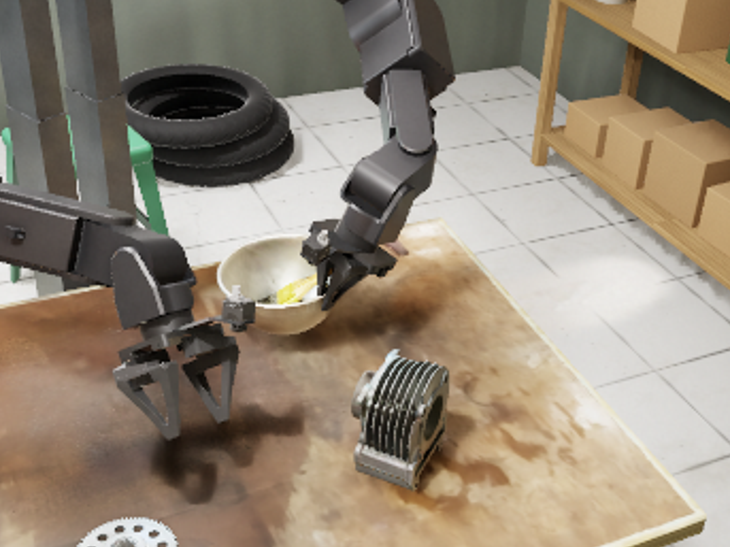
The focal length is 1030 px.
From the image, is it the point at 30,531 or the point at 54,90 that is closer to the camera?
the point at 30,531

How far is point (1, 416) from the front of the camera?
127.1 cm

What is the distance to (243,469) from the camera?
120.3 cm

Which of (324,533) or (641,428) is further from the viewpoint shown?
(641,428)

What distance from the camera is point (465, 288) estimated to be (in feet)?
5.009

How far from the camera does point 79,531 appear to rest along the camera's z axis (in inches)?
44.15

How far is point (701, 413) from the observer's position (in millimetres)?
2347

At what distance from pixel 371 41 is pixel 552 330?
4.538 ft

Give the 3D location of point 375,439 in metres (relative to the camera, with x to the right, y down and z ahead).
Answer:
(0.012, 0.185, 1.157)

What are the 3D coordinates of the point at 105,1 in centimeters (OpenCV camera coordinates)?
(-34.7, -36.5, 139.9)

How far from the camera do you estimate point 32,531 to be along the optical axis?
3.676ft

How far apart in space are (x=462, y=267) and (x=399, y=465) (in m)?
0.487

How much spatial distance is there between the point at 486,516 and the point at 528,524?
0.157 feet

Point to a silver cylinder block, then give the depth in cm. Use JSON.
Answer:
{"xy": [384, 405], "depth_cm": 115.1}

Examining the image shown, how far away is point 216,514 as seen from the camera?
1.145m

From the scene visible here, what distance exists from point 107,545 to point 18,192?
37.9 centimetres

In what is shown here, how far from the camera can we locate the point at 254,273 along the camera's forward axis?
4.660ft

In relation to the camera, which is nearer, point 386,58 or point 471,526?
point 471,526
